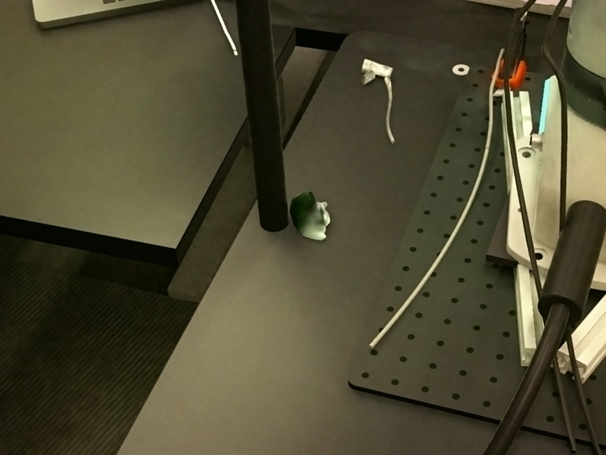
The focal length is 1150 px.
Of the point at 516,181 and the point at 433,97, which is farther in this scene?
the point at 433,97

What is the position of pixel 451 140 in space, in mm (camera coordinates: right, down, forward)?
(150, -88, 1151)

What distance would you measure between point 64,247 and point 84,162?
984 millimetres

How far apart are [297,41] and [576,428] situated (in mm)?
648

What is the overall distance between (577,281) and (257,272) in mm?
311

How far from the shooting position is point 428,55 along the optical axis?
1271 millimetres

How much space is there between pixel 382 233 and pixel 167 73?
377 mm

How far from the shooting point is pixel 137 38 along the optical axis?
4.483 feet

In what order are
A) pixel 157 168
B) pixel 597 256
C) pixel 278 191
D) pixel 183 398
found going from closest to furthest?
pixel 597 256 → pixel 183 398 → pixel 278 191 → pixel 157 168

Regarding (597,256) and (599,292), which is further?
(599,292)

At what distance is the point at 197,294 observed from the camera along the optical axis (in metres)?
2.026

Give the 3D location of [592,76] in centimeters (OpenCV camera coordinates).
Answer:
(23.9, -12.5, 94.9)

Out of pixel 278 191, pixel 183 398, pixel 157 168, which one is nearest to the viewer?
pixel 183 398

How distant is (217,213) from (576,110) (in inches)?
49.93

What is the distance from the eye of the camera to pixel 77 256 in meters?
2.145

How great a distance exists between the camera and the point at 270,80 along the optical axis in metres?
0.966

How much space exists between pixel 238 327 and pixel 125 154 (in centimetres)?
30.0

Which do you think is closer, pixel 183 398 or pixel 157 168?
pixel 183 398

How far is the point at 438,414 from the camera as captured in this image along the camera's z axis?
926 millimetres

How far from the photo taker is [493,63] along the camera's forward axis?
125.6 cm

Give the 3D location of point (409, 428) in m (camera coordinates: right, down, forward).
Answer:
(0.085, 0.161, 0.918)

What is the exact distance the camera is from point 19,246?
2171mm

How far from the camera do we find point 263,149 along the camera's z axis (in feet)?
3.325
